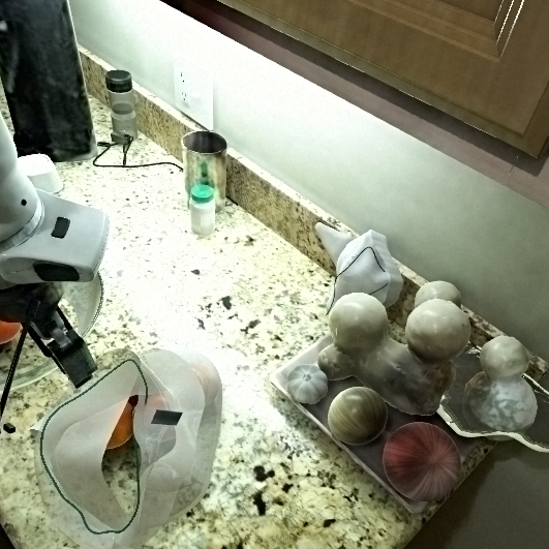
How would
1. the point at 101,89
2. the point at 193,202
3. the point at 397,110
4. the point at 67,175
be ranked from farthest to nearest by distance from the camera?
the point at 101,89, the point at 67,175, the point at 193,202, the point at 397,110

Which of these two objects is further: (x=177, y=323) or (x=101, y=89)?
(x=101, y=89)

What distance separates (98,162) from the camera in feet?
3.842

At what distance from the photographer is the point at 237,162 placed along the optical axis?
1044 mm

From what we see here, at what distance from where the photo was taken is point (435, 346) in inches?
26.46

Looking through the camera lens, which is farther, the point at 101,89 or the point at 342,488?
the point at 101,89

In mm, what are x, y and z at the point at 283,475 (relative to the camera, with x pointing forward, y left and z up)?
(663, -12, -267)

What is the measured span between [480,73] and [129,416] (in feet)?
1.833

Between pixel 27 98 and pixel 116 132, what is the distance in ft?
0.687

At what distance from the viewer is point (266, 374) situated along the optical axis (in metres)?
0.782

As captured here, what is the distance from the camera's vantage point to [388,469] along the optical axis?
0.622 meters

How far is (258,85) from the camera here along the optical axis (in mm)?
936

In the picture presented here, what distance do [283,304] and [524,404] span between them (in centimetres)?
41.3

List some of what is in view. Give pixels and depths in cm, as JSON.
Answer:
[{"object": "red onion", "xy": [416, 450], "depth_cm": 60.4}, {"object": "garlic bulb", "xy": [314, 383], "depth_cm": 70.4}, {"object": "white bag", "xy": [185, 407], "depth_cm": 63.7}]

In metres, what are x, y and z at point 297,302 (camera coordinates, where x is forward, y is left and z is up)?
(0.905, -0.041, -0.051)

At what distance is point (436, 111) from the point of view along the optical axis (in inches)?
13.82

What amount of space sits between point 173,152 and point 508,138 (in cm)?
100.0

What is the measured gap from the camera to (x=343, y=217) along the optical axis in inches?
35.81
